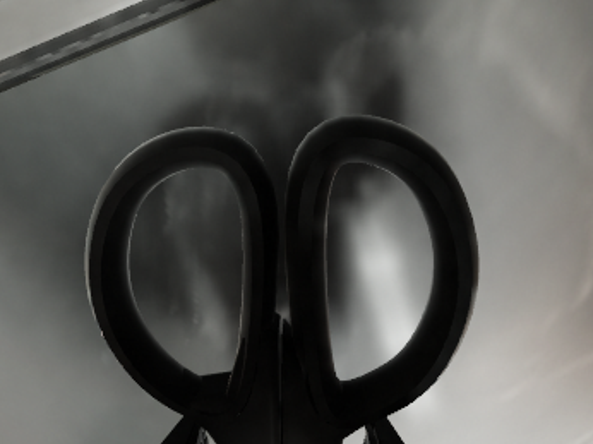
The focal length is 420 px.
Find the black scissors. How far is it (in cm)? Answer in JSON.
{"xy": [264, 426], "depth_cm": 8.5}
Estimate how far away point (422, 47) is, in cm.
8.9
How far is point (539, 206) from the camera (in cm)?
10.4
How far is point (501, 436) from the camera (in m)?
0.14
